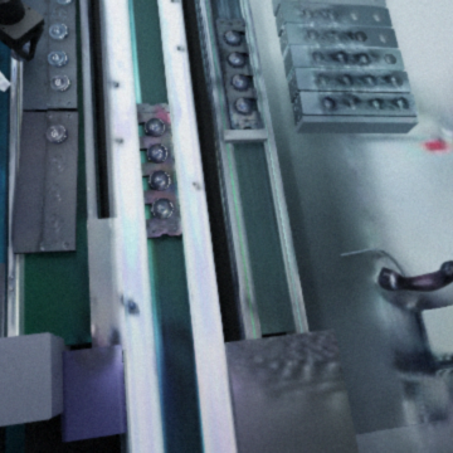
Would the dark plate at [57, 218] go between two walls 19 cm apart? yes
